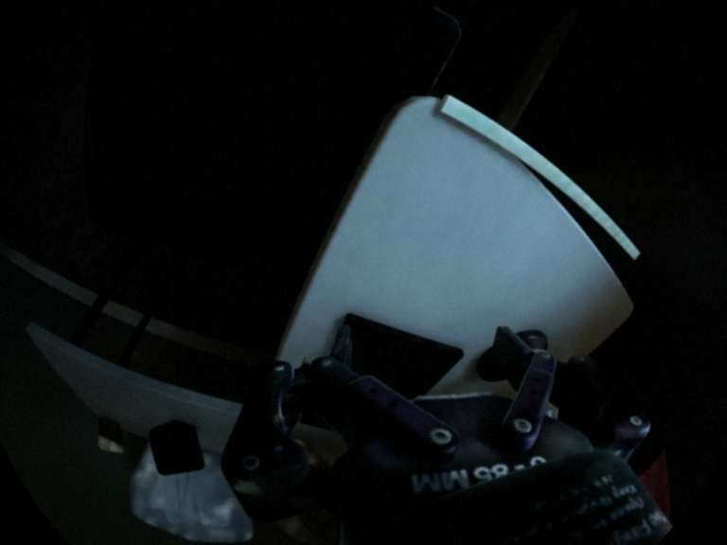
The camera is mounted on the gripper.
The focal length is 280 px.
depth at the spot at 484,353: 264mm.
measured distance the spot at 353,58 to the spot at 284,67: 59mm.
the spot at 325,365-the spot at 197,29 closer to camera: The spot at 325,365.
